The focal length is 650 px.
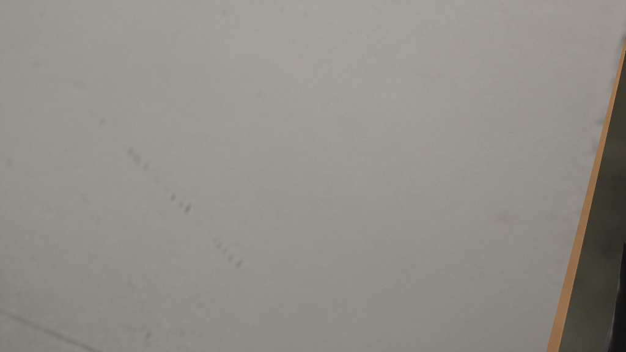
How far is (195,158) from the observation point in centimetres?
30.1

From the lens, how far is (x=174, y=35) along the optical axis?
0.33 m

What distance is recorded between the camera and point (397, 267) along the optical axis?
0.28 meters

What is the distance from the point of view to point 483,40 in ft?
1.07

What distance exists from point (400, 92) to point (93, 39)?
0.511ft

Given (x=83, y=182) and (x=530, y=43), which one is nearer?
(x=83, y=182)

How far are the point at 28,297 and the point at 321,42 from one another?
18.0cm

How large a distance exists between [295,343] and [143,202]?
0.09 meters

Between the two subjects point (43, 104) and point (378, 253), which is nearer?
point (378, 253)

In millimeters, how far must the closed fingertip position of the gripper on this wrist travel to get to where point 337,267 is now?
153

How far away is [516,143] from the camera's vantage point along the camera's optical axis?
0.30m

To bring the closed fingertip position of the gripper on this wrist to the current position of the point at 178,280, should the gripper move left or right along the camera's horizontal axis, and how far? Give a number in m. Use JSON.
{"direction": "left", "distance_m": 0.047}

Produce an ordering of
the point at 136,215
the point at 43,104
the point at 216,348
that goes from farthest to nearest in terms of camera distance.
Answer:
1. the point at 43,104
2. the point at 136,215
3. the point at 216,348

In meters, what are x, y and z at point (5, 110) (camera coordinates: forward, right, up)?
(0.311, -0.147, 0.031)

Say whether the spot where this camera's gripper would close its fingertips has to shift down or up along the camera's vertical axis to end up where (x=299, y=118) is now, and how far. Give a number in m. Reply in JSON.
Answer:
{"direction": "up", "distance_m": 0.050}

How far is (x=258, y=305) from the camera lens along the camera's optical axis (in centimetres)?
27.5

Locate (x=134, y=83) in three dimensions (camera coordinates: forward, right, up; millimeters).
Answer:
(317, -87, 45)

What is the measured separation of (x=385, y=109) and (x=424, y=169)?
0.04m

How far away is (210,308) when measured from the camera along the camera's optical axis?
27.5 centimetres

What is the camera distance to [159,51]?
0.32 meters

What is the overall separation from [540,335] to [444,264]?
49 mm

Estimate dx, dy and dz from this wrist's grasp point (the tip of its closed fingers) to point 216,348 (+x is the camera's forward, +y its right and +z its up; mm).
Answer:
(137, -30, -49)

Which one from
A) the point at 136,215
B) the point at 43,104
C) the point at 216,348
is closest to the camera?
the point at 216,348

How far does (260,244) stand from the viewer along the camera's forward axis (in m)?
0.29

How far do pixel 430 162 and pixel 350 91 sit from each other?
0.171ft

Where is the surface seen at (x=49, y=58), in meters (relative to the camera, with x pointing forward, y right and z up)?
(0.322, -0.130, 0.058)

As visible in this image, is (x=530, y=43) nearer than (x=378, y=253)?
No
